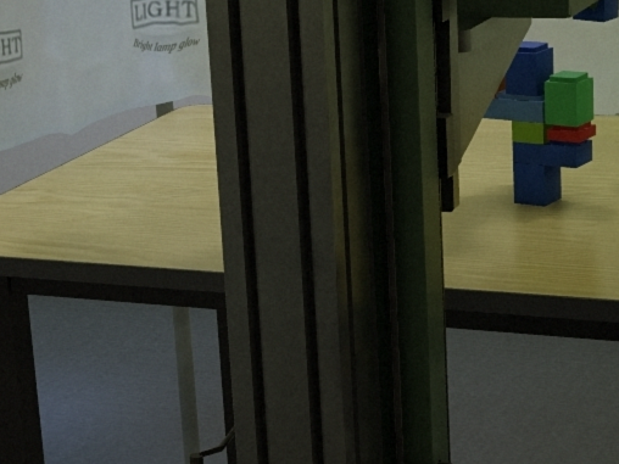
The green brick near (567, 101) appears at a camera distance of 1.8 m.
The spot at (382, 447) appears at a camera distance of 1.4 m.
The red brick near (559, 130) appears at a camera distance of 1.8 m.
